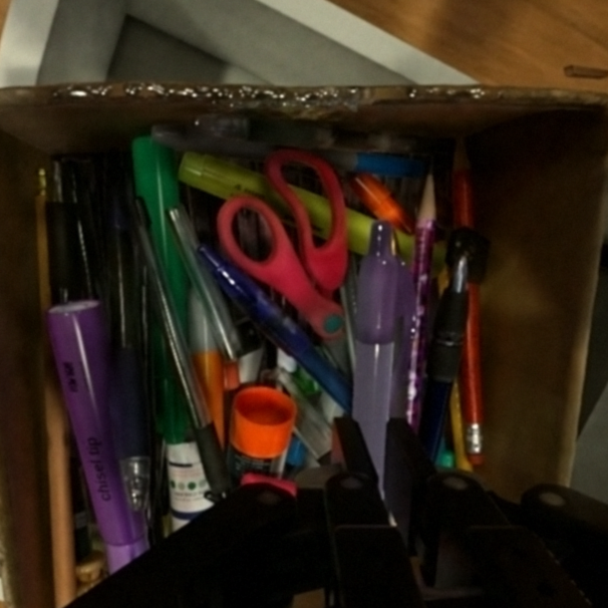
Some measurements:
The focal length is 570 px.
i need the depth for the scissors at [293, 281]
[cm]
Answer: 22.7cm.
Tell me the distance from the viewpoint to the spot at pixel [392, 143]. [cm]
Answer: 23.5cm.
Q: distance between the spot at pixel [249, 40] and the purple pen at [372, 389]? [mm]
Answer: 220mm.
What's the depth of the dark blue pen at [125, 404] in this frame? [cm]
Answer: 18.9cm.
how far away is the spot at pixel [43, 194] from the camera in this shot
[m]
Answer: 0.209m.
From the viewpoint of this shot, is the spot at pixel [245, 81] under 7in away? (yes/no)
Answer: No.
